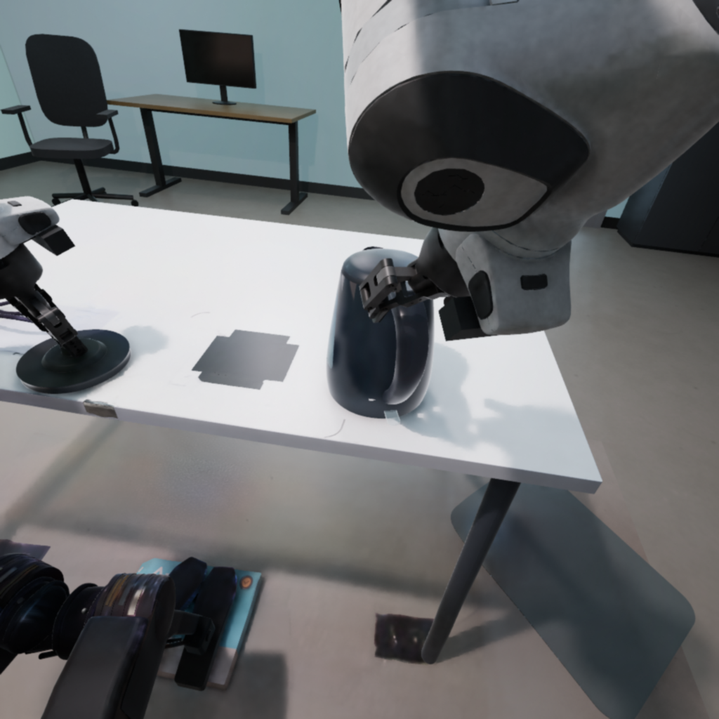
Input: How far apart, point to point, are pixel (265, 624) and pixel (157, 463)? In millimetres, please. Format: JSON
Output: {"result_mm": 664}
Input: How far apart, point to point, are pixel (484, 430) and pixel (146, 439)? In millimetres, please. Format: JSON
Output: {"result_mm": 1325}
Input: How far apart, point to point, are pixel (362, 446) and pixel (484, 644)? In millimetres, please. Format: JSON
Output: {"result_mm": 837}
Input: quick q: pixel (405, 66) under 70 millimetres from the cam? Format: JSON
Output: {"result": false}
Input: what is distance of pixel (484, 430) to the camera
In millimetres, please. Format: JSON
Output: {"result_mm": 586}
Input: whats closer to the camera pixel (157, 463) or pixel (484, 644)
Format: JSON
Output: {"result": "pixel (484, 644)"}
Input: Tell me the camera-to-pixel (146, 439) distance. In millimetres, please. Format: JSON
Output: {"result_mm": 1499}
